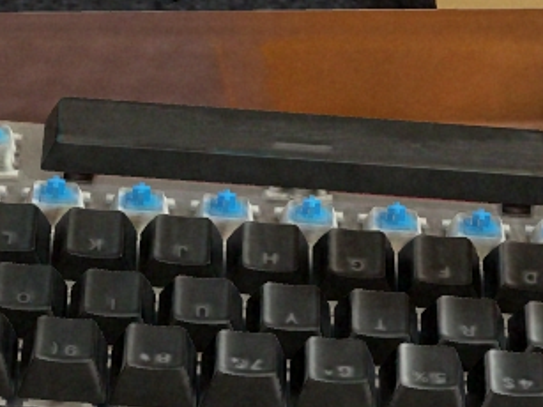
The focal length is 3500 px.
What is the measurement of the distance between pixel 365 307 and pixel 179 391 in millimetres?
48

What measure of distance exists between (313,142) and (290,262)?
0.041m

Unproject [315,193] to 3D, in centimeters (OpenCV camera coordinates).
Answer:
(1.0, -0.2, 80.7)

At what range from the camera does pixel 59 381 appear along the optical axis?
73.8 centimetres

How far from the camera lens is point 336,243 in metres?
0.775

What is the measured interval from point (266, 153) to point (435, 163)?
0.128ft

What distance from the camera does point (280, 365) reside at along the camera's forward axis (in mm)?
744

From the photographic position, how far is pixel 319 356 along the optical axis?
2.437 feet

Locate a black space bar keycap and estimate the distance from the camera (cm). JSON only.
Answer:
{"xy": [375, 153], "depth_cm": 80.0}

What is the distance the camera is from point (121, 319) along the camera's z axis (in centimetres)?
75.1

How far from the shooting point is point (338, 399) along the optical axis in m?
0.740

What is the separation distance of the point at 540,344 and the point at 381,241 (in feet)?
0.149

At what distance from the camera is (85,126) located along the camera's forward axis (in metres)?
0.798

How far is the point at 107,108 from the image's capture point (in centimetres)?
80.2

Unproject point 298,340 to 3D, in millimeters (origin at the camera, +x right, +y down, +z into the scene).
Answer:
(6, 30, 754)
